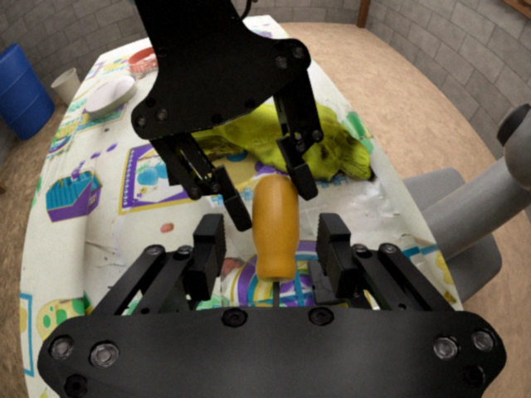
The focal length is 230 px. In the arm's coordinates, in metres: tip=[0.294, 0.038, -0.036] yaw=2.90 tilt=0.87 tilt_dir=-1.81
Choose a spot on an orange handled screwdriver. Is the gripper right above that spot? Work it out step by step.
Orange handled screwdriver: pixel (269, 204)
Spot straight below the gripper: (271, 247)
Gap right in the picture ≈ -0.001 m
Gap up in the picture ≈ 0.020 m
Picture right, in the arm's axes = (cos(yaw), sin(yaw)) = (cos(2.90), sin(2.90)) = (-0.971, 0.239)
Picture up, in the arm's axes = (-sin(yaw), cos(yaw)) = (-0.239, -0.971)
Move = gap right · picture right + gap up · picture up = -0.001 · (-0.971, 0.239) + 0.020 · (-0.239, -0.971) = (-0.004, -0.020) m
Target = tip + move = (0.294, 0.038) + (-0.004, -0.020) = (0.290, 0.018) m
Distance to move = √((-0.004)² + (-0.020)²) = 0.02040 m
Lined up (within 0.02 m)? 0.02040 ≥ 0.02, so no
